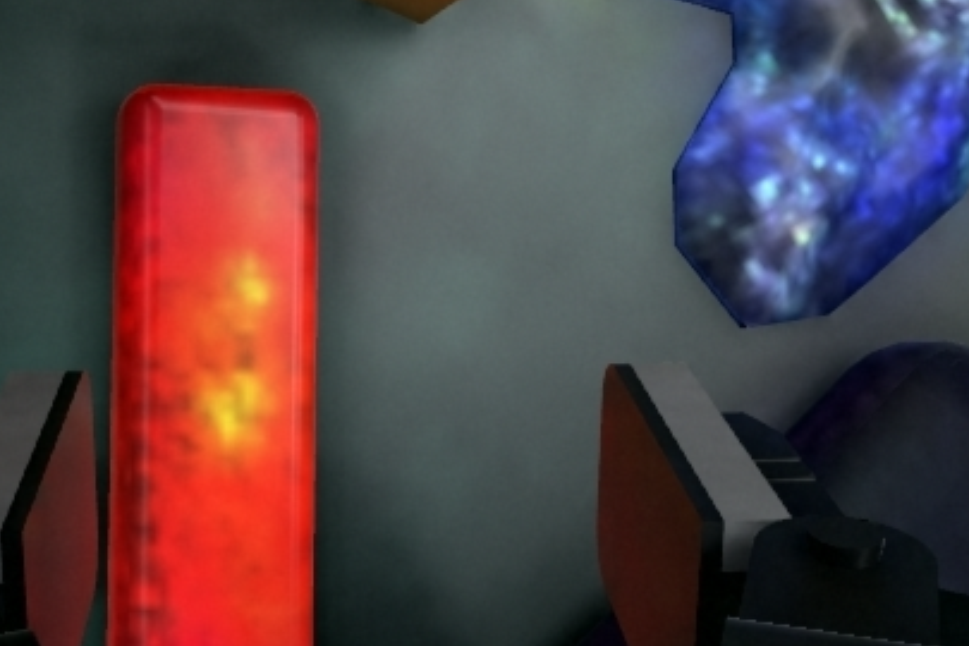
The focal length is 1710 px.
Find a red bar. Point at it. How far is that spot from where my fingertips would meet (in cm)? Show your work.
Where the fingertips would meet: pixel (348, 482), depth ≈ 15.7 cm
Red bar: pixel (223, 388), depth ≈ 20.6 cm
Forward = object depth - fingertip depth = 20.6 - 15.7 = 4.9 cm
Right of the fingertips ≈ -1.5 cm
Down from the fingertips ≈ -0.5 cm
Total distance = √(forward² + right² + down²) = √(4.9² + (-1.5)² + (-0.5)²) = 5.1 cm
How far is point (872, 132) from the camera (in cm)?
22.6
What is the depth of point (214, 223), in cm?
20.7
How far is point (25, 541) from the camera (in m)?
0.123
